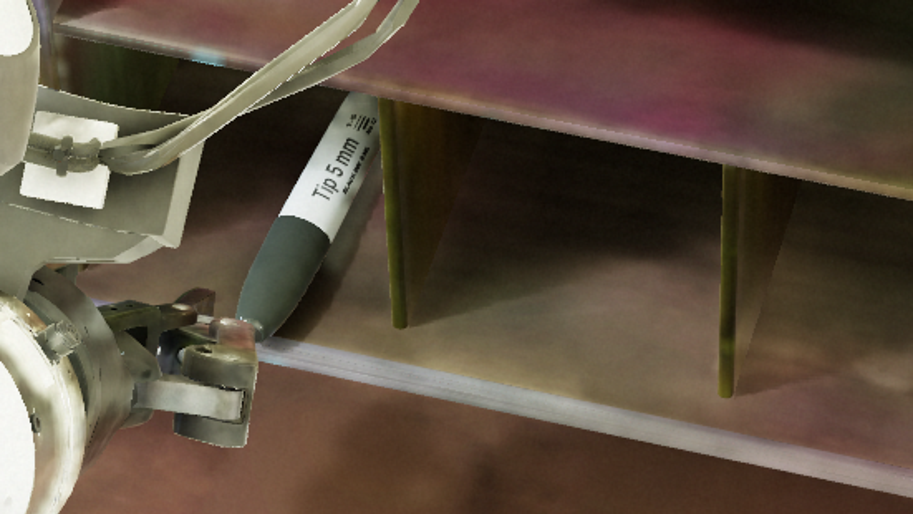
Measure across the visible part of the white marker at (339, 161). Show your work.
Real size: about 2.1 cm
Edges: (315, 149), (366, 175)
Size in the image = sqrt((366 - 315)^2 + (175 - 149)^2) = 57 px
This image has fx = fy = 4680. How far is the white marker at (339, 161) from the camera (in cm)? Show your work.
Distance = focal length * real size / size in the image = 4680 * 2.1 / 57 = 172.4 cm
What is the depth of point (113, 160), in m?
1.340
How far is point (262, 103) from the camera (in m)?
1.340
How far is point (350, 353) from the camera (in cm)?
166.7
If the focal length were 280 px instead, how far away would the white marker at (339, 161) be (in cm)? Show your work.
Distance = focal length * real size / size in the image = 280 * 2.1 / 57 = 10.3 cm
